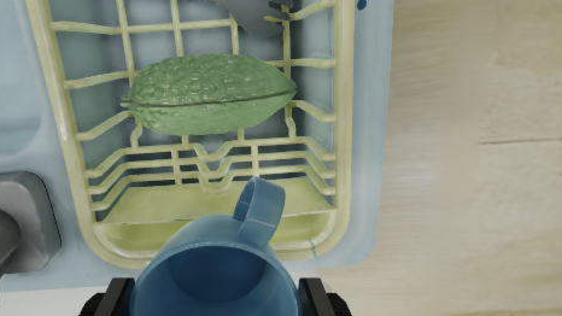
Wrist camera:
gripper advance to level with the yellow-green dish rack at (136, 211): 7.8 cm.
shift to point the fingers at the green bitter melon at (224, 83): Right 0.2 cm and up 6.9 cm.
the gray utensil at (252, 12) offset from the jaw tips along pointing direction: 12.4 cm.
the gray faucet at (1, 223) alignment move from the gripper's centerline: Left 10.3 cm and up 0.8 cm.
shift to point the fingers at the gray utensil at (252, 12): Right 1.8 cm and up 10.5 cm.
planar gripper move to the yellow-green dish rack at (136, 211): Left 4.6 cm and up 0.1 cm.
